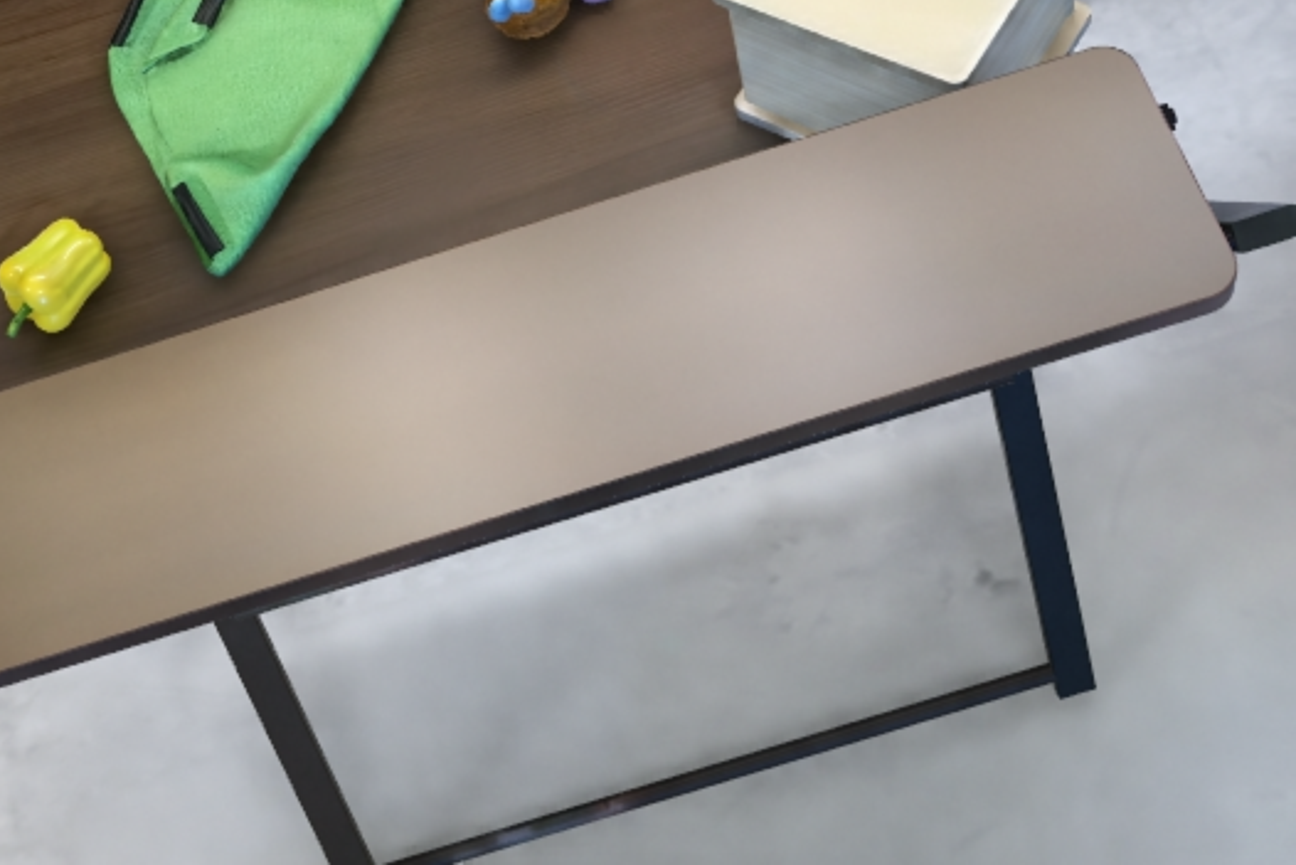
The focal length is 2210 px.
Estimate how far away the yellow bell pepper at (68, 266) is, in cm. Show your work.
True span ~ 6.3 cm
Edge pixels: (14, 310), (100, 242)
Apparent span = sqrt((100 - 14)**2 + (310 - 242)**2) = 110 px
Distance from the camera = focal length * true span / apparent span = 2210 * 6.3 / 110 = 126.6 cm
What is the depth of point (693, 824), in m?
1.760
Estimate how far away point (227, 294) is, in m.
1.257
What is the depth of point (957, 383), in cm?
100.4
